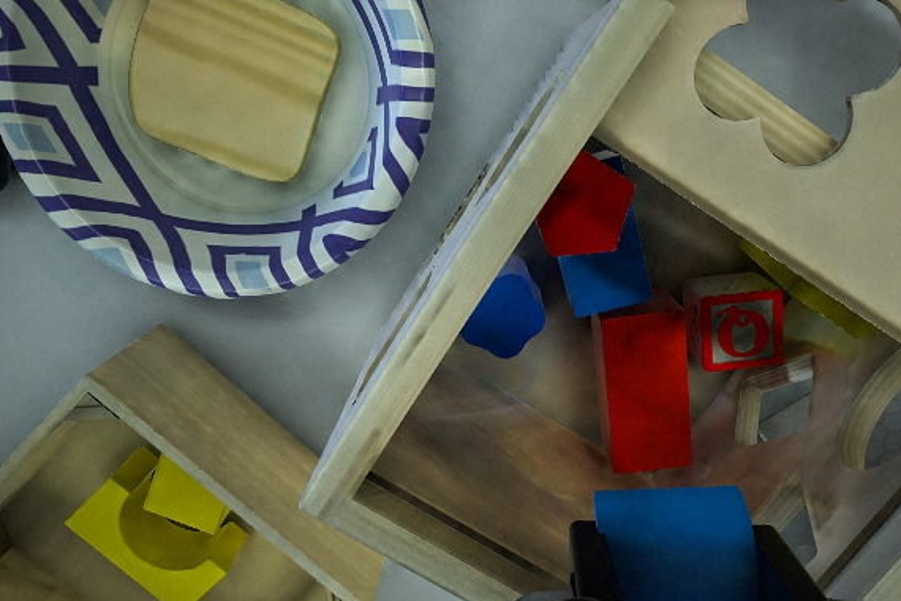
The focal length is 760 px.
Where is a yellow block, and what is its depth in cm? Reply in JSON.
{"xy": [116, 524], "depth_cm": 30.2}
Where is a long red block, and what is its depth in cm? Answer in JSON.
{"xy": [629, 399], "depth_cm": 28.0}
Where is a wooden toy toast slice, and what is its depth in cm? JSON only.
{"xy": [233, 94], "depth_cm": 28.0}
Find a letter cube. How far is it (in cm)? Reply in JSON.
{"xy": [745, 325], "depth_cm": 27.6}
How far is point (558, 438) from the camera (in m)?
0.301
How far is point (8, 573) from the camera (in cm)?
32.8
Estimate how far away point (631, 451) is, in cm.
28.5
